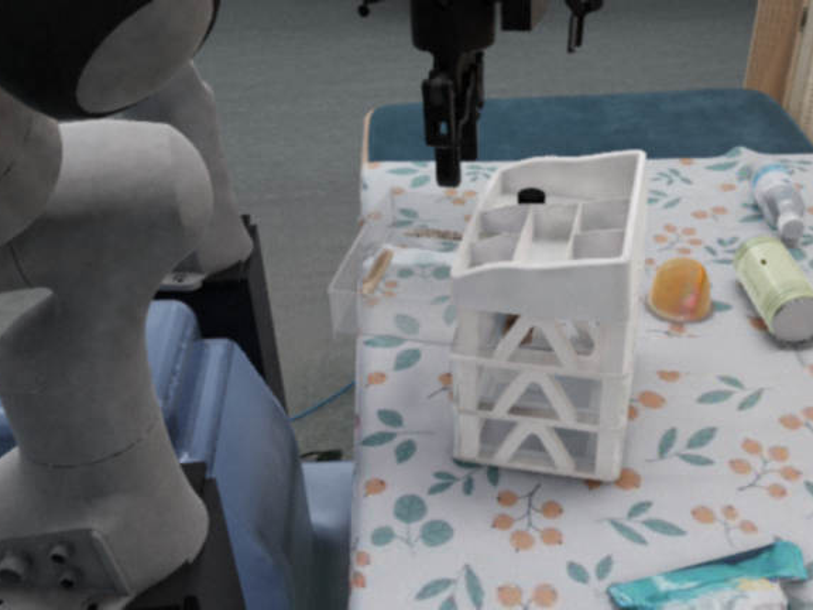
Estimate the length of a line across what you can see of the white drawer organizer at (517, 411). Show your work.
Physical span ~ 28.6 cm
Edges: (329, 285), (637, 317)
Span in the image = sqrt((637 - 329)**2 + (317 - 285)**2) = 310 px
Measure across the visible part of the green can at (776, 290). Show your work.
Physical span ~ 6.4 cm
Edges: (755, 305), (803, 273)
Span in the image = sqrt((803 - 755)**2 + (305 - 273)**2) = 58 px
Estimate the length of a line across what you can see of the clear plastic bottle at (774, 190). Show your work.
Physical span ~ 5.3 cm
Edges: (756, 199), (793, 181)
Span in the image = sqrt((793 - 756)**2 + (199 - 181)**2) = 41 px
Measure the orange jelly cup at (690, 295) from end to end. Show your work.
Physical span ~ 8.5 cm
Edges: (653, 277), (714, 307)
Span in the image = sqrt((714 - 653)**2 + (307 - 277)**2) = 68 px
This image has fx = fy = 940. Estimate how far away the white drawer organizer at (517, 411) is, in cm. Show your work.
Depth = focal length * physical span / span in the image = 940 * 28.6 / 310 = 86.7 cm
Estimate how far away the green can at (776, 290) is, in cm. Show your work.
Depth = focal length * physical span / span in the image = 940 * 6.4 / 58 = 103.7 cm
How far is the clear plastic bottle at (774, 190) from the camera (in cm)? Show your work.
Depth = focal length * physical span / span in the image = 940 * 5.3 / 41 = 121.5 cm
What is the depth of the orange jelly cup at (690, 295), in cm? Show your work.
Depth = focal length * physical span / span in the image = 940 * 8.5 / 68 = 117.5 cm
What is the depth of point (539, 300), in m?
0.792
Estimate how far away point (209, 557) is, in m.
0.856
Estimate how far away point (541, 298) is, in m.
0.791
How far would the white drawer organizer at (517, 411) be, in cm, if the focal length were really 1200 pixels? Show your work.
Depth = focal length * physical span / span in the image = 1200 * 28.6 / 310 = 110.7 cm
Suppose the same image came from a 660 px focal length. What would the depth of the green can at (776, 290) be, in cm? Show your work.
Depth = focal length * physical span / span in the image = 660 * 6.4 / 58 = 72.8 cm
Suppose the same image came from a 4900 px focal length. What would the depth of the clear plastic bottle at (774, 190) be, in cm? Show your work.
Depth = focal length * physical span / span in the image = 4900 * 5.3 / 41 = 633.4 cm
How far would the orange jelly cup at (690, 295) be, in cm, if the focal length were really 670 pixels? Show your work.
Depth = focal length * physical span / span in the image = 670 * 8.5 / 68 = 83.8 cm
